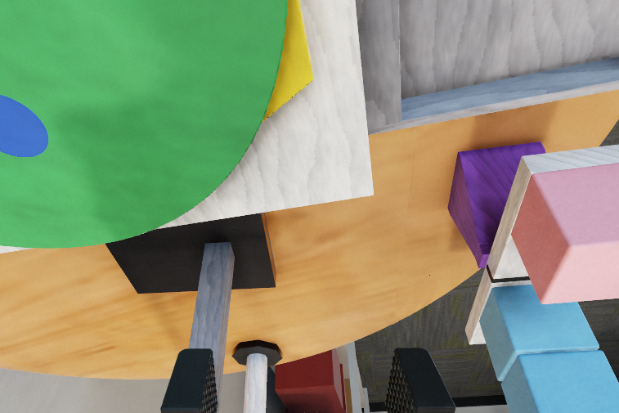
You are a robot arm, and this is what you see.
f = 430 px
* **end effector proximity winner the blue building block seen at column 513, row 317 vs the pink building block seen at column 567, row 233:** pink building block
* **claw alignment to the spot at pixel column 574, row 163 (inches; count right and up as positive):** [+3, +1]
* **the plank seen at column 500, row 256 depth (inches):** 6
* **end effector to the spot at pixel column 574, row 163 axial (inches):** 2
* **the plank seen at column 500, row 256 lateral displacement from the fingertips (inches; count right as positive):** +3
* **the spot at pixel column 581, row 294 horizontal offset from tool tip (inches; count right as positive):** +3
